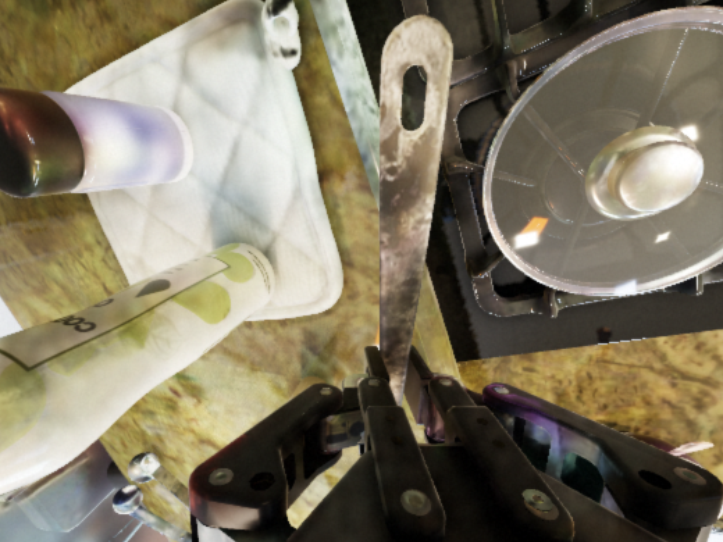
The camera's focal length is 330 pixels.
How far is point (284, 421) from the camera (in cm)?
10.0
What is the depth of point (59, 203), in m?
0.303
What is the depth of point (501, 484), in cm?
7.3
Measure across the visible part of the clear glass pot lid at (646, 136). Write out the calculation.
Real span ≈ 18.7 cm
Opposite edges: (595, 34), (712, 268)
Apparent span = √((712 − 595)² + (268 − 34)²) = 262 px
